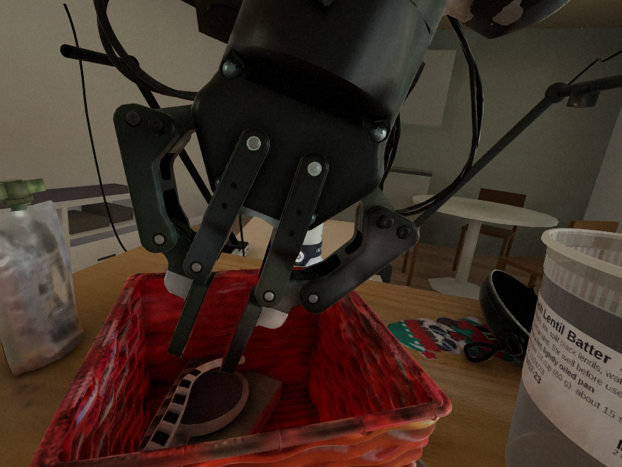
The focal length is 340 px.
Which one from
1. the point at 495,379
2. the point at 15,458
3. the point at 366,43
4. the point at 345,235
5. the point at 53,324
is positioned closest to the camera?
the point at 366,43

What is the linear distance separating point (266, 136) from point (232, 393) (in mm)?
157

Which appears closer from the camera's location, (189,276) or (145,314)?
(189,276)

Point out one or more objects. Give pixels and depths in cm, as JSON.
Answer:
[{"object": "black case", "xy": [513, 309], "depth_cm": 38.3}, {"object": "package", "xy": [27, 251], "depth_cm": 22.2}]

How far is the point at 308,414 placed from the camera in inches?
8.72

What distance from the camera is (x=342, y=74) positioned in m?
0.109

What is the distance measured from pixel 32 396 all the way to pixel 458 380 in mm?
307

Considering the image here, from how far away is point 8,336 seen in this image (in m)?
0.215

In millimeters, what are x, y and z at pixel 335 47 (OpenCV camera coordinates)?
(7, -58, 106)

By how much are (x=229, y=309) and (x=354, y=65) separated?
16.5 cm

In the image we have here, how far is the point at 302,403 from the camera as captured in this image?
231 millimetres

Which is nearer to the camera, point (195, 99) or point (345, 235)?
point (195, 99)

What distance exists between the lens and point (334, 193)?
142 millimetres

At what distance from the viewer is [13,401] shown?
201 millimetres

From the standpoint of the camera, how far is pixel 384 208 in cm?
14.3

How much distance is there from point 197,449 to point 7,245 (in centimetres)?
20.7

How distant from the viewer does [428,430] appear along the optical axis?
0.421 ft

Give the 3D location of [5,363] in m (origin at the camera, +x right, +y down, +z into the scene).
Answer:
(-0.218, 0.092, 0.230)
